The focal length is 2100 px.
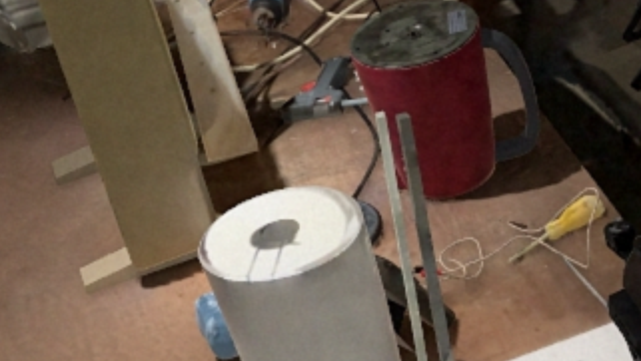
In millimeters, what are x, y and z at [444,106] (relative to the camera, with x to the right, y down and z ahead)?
(145, -87, 2460)

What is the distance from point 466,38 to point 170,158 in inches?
14.67

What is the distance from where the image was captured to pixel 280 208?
2.223m

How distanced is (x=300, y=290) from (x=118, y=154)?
0.425 metres

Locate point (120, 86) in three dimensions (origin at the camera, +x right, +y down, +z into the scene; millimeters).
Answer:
(-226, -106, 2418)

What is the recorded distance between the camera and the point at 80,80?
94.59 inches

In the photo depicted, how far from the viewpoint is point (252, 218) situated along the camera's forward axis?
2.220 meters

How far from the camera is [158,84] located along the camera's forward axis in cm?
242.8

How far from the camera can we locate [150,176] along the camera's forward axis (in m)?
2.482

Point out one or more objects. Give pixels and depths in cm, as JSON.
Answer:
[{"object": "white paper towel roll", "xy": [298, 286], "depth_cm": 211.5}]

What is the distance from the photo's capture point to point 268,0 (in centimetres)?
302.2

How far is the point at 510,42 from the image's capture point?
249.1 centimetres

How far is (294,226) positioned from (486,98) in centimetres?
40.7

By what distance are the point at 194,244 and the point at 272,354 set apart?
0.403 metres

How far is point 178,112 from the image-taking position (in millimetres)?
2457

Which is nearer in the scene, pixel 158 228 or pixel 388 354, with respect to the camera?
pixel 388 354
